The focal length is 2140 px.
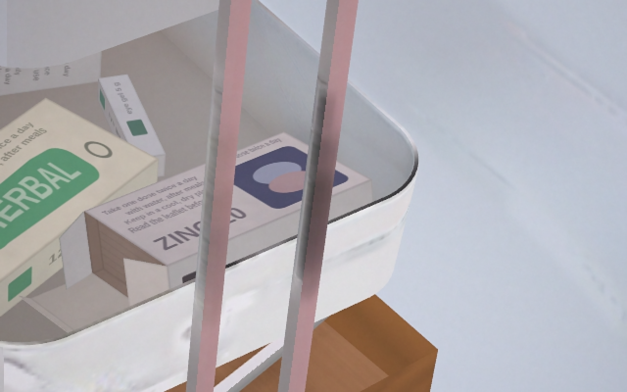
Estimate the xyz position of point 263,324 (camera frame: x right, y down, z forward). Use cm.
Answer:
(-2.9, 7.4, 123.6)

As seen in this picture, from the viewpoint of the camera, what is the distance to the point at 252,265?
3.900 ft

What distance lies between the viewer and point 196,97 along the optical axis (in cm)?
142.0

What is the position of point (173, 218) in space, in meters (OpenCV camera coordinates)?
(-0.081, 0.013, 1.246)

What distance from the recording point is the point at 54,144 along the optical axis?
1.325 meters

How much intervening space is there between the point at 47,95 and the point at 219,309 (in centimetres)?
30.0

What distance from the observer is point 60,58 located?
3.297 ft

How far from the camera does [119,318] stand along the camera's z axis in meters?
1.141

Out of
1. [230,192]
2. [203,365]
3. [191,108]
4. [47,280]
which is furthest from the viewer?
[191,108]

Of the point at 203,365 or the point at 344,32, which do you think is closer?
the point at 344,32

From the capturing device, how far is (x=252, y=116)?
1410mm

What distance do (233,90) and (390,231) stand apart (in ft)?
0.746

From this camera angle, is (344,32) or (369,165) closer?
(344,32)

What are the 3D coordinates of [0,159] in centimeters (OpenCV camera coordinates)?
(-19.1, -2.2, 130.9)

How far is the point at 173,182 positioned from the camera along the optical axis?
1.285 m

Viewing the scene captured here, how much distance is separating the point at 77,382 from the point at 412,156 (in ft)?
0.822

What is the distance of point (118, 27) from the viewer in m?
1.016

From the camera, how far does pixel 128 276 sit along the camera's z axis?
1217 mm

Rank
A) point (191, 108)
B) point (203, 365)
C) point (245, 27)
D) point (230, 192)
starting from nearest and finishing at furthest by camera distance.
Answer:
point (245, 27)
point (230, 192)
point (203, 365)
point (191, 108)

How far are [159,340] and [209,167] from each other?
0.425 feet

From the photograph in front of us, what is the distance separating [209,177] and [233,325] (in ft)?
0.470

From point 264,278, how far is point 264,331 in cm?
4.8

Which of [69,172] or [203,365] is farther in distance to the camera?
[69,172]
